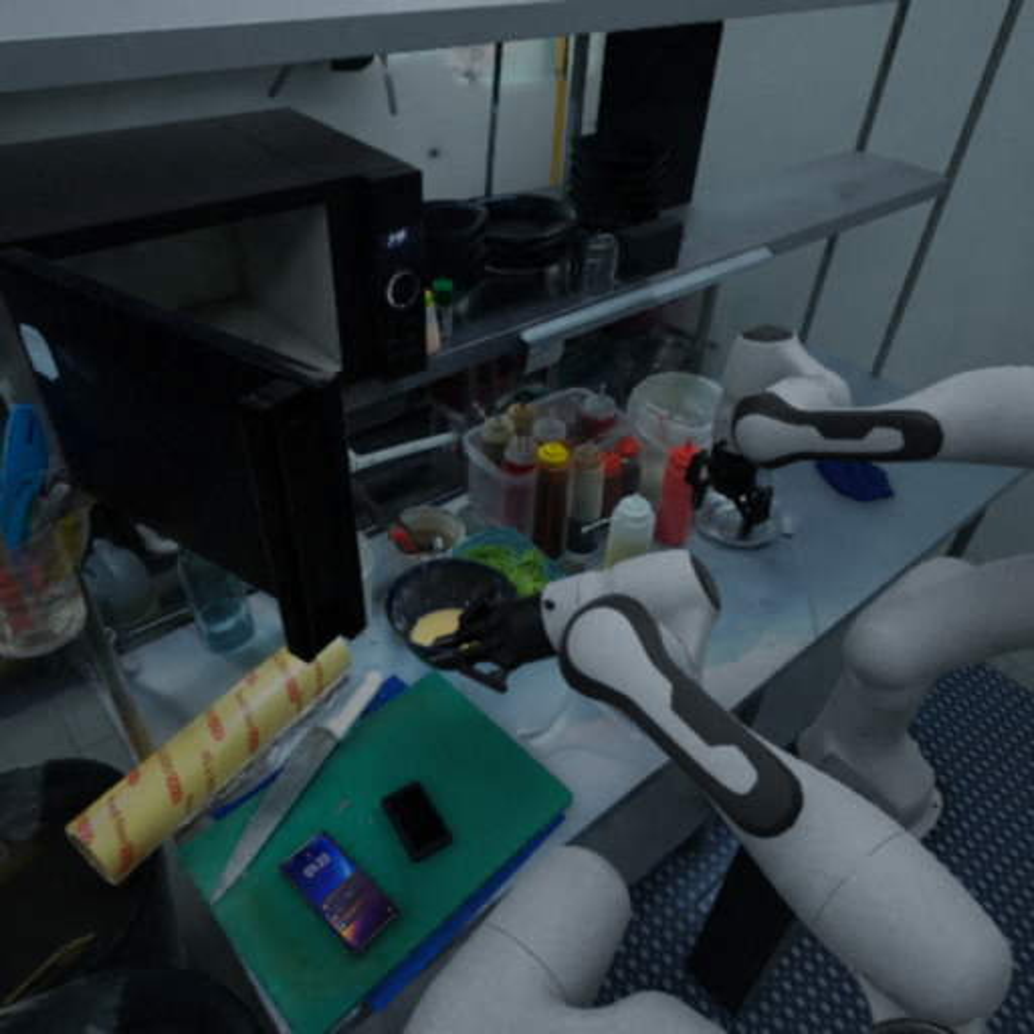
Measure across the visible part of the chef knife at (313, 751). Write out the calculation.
Physical size ≈ 35.9 cm
Edges: (228, 861), (377, 670)
Size in pixels = √((377 - 228)² + (861 - 670)²) = 242 px
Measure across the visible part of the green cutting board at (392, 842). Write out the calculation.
Physical size ≈ 47.4 cm
Edges: (238, 951), (525, 749)
Size in pixels = √((525 - 238)² + (951 - 749)²) = 351 px
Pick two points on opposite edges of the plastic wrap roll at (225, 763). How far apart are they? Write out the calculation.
Physical size ≈ 13.3 cm
Edges: (191, 722), (248, 791)
Size in pixels = √((248 - 191)² + (791 - 722)²) = 89 px
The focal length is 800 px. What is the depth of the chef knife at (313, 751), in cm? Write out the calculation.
Depth = focal length × physical size / size in pixels = 800 × 35.9 / 242 = 118.7 cm
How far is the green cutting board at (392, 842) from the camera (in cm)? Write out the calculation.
Depth = focal length × physical size / size in pixels = 800 × 47.4 / 351 = 108.0 cm
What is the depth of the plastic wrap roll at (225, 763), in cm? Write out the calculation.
Depth = focal length × physical size / size in pixels = 800 × 13.3 / 89 = 119.6 cm
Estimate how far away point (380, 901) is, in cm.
106.0
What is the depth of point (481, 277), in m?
1.222
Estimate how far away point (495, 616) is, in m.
0.927
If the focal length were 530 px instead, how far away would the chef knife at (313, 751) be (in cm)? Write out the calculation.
Depth = focal length × physical size / size in pixels = 530 × 35.9 / 242 = 78.6 cm
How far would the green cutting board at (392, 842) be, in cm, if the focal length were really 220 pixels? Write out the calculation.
Depth = focal length × physical size / size in pixels = 220 × 47.4 / 351 = 29.7 cm
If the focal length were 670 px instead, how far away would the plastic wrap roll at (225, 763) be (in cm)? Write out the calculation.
Depth = focal length × physical size / size in pixels = 670 × 13.3 / 89 = 100.1 cm
